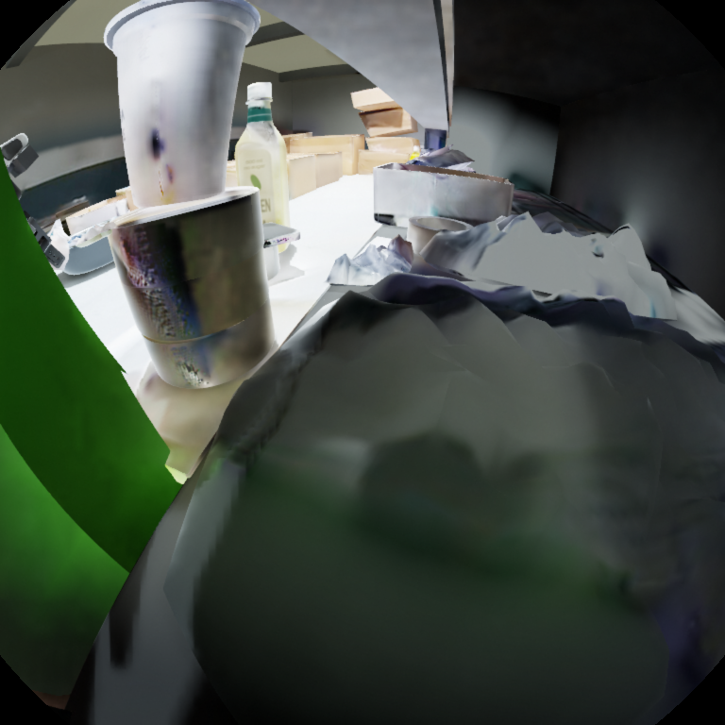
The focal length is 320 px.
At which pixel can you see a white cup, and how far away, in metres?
(163, 106), 0.118 metres

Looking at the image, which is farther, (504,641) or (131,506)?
(131,506)

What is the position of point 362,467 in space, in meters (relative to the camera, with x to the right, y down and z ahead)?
(0.000, 0.040, 0.117)

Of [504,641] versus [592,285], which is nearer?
[504,641]

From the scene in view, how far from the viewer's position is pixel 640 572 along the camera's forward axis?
79mm

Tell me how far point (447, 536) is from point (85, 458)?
0.495 ft

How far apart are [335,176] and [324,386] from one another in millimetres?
1273

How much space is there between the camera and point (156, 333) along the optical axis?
0.184 meters

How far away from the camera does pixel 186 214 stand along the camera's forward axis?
145 millimetres

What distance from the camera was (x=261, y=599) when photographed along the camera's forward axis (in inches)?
3.17

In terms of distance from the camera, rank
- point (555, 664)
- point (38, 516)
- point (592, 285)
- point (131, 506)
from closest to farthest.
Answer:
point (555, 664) → point (38, 516) → point (131, 506) → point (592, 285)

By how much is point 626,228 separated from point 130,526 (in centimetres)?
61.3

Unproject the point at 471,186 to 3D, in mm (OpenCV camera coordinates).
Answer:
(189, -306, 478)

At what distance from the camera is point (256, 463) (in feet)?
0.432

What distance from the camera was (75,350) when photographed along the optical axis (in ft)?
0.306

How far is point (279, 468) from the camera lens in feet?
0.409

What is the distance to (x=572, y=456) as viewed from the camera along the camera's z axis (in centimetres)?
10.9

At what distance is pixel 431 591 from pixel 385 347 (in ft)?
0.413

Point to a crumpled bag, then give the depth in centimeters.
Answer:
(402, 254), 37.9 centimeters
